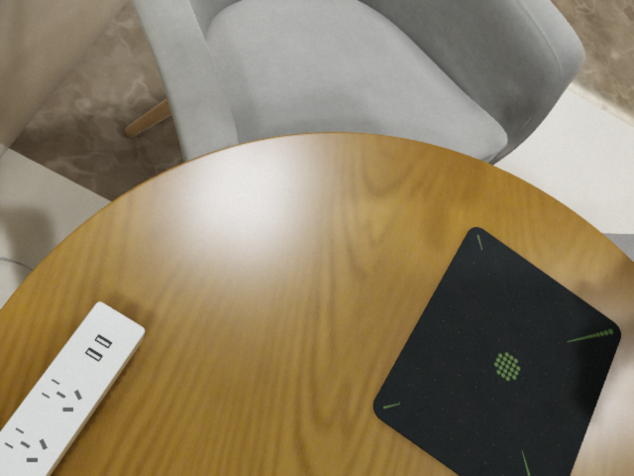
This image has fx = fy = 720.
The vector from pixel 345,94 to the white power strip at pixel 45,408 has a length of 29.7 in.
The distance between the lens and the white power strip at pixel 45,408 is 22.1 in.
The difference in camera distance, pixel 379,58 minus pixel 173,353, is 23.7 in.
The difference in camera distance, pixel 345,94 minus pixel 68,449, is 23.0 in.
Looking through the camera, pixel 311,0 is about 50.9 in away.
A string stretched from pixel 311,0 to pixel 628,402 would measure 34.2 in.
